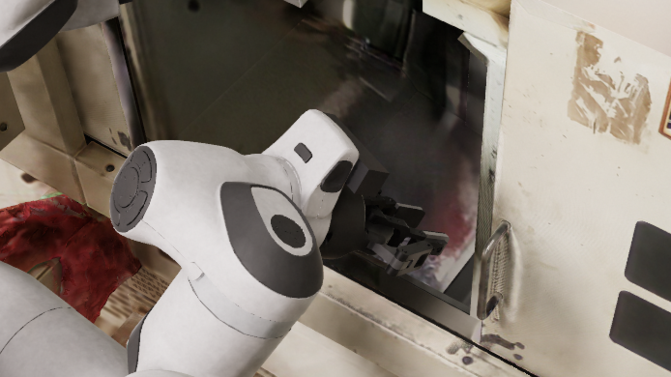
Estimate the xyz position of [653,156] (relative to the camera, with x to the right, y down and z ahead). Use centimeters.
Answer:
(26.4, -2.7, 105.2)

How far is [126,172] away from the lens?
1004 mm

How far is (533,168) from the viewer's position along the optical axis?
1161 mm

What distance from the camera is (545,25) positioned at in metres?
1.024

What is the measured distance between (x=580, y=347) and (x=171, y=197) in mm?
534

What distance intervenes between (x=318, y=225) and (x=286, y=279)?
131 mm

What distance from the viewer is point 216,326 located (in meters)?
0.967

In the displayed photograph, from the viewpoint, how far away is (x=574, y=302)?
1.267 meters

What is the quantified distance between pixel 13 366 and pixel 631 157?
566 mm

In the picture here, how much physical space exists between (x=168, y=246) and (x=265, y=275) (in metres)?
0.081

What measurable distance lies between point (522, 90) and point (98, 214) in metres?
0.928

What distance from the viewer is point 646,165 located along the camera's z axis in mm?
1065

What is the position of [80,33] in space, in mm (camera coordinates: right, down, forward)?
(-287, -176, 1483)

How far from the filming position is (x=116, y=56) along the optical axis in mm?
1492

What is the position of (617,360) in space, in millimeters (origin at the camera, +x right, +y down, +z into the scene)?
(287, 175, 1292)

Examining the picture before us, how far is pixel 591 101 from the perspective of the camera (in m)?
1.053

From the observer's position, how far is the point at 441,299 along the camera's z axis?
1.482 meters
